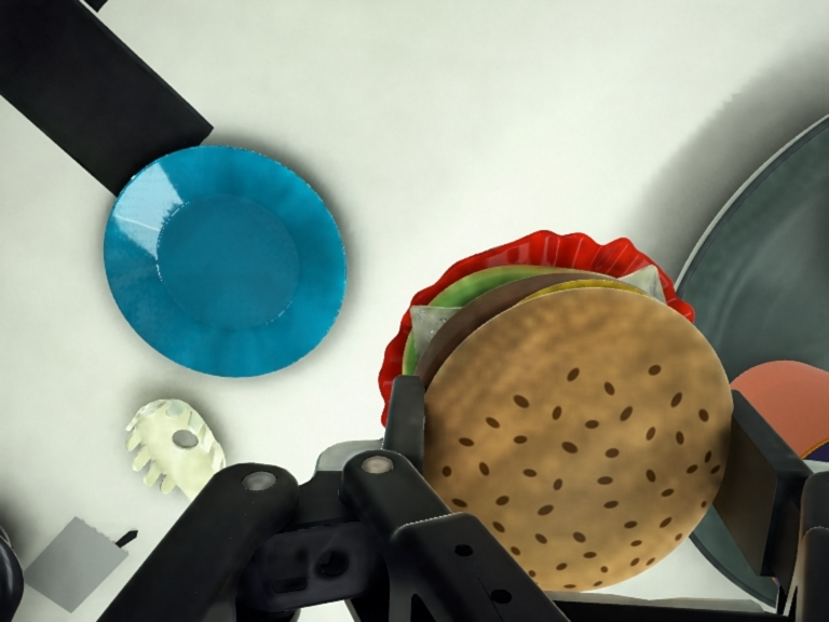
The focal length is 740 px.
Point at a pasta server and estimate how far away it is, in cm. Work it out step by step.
Position in the image: (163, 458)
Edges: (143, 477), (202, 418)
Size in pixels = √((202 − 143)² + (477 − 418)²) = 83 px
Actual size ≈ 3.7 cm
Depth = focal length × actual size / size in pixels = 740 × 3.7 / 83 = 33.0 cm
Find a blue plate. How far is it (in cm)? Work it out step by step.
Position in the image: (215, 265)
Edges: (103, 261), (346, 261)
Size in pixels = 346 − 103 = 243 px
Actual size ≈ 10.0 cm
Depth = focal length × actual size / size in pixels = 740 × 10.0 / 243 = 30.5 cm
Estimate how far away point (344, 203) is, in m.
0.301
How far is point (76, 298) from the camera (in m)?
0.318
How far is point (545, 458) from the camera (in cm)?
13.6
